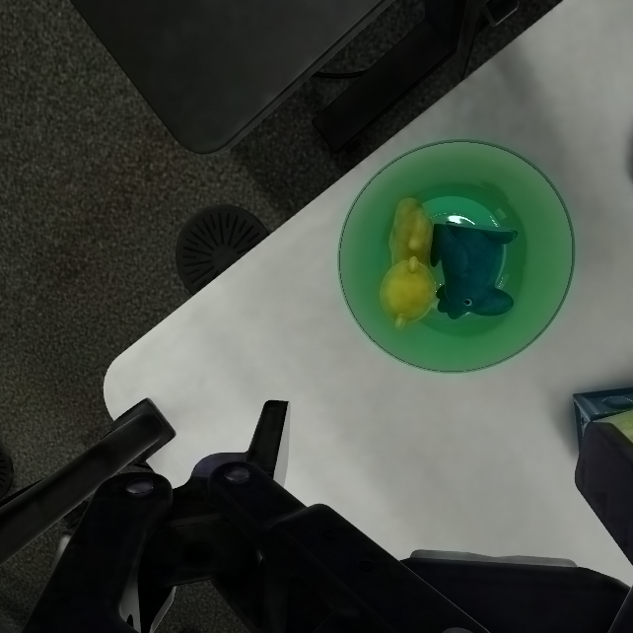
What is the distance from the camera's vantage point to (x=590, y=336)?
0.422m

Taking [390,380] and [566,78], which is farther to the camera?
[390,380]

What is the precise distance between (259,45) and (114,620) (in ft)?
1.074

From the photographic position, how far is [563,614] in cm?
8.1

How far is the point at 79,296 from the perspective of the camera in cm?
121.9

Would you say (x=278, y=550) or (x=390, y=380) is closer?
(x=278, y=550)

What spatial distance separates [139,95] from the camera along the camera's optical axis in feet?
3.655

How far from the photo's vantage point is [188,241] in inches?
44.99

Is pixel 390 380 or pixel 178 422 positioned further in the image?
pixel 178 422

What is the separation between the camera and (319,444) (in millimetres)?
484

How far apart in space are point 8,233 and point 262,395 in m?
1.001

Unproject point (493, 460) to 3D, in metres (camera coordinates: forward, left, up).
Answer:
(0.455, -0.152, -0.125)

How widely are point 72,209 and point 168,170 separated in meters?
0.236

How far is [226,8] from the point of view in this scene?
33.3cm

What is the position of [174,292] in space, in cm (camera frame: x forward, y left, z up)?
(117.3, 30.3, 4.7)

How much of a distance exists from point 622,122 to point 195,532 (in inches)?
16.53

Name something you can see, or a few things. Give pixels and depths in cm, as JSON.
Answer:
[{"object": "yellow toy", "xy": [405, 280], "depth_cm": 36.5}, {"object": "dark teal toy", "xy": [465, 266], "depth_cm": 37.7}]

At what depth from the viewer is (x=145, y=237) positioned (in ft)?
3.819
